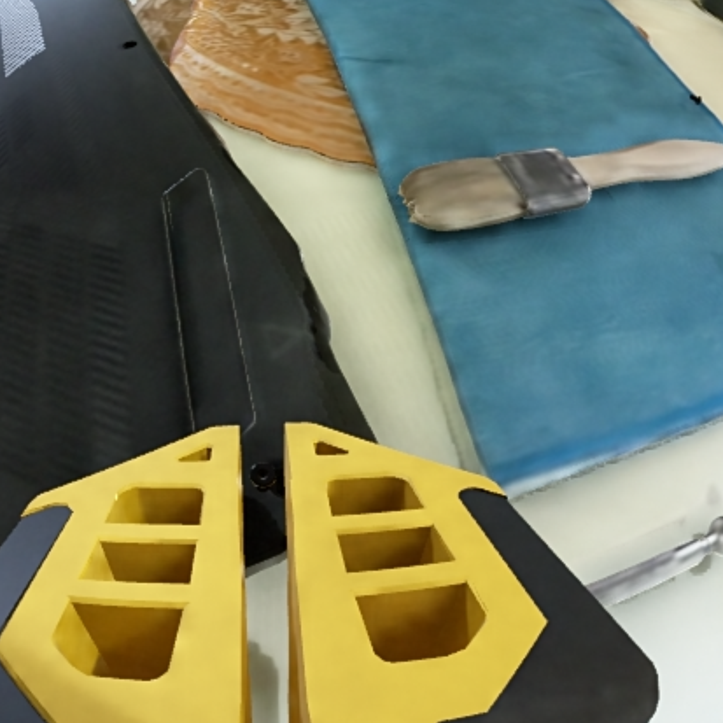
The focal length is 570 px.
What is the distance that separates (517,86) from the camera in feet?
0.700

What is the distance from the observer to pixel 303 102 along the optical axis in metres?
0.200

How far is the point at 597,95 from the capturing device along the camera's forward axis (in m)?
0.217

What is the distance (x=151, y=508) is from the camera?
70mm

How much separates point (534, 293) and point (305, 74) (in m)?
0.131

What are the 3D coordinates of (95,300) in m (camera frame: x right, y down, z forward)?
(-0.060, -0.013, 0.119)

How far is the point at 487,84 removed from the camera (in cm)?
21.1

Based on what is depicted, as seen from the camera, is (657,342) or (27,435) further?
(657,342)

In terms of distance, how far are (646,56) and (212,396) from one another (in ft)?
0.920

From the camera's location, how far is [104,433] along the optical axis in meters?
0.105

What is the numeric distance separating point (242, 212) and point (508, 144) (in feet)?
0.356

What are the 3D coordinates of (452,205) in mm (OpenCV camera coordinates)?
(27, -44, 161)

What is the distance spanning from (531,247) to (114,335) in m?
0.122

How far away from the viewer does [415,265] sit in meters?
0.163

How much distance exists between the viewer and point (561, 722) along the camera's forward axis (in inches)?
1.37

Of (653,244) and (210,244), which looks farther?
(653,244)

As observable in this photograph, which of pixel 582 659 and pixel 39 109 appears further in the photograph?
pixel 39 109
